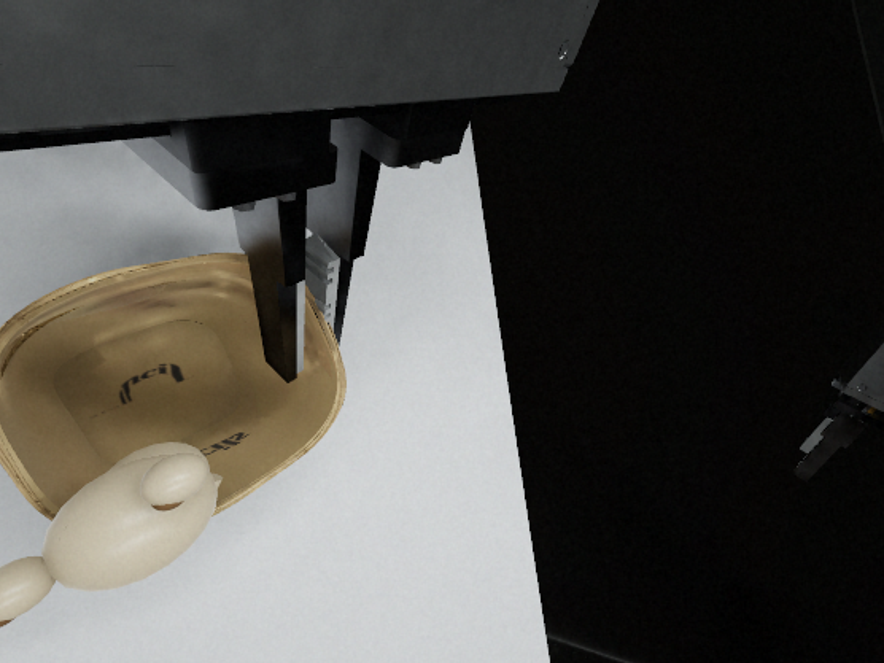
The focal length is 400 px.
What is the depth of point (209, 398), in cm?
16.1
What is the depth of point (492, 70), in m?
0.09
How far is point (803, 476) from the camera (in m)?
0.37
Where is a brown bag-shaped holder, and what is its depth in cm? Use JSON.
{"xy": [77, 409], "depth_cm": 13.3}
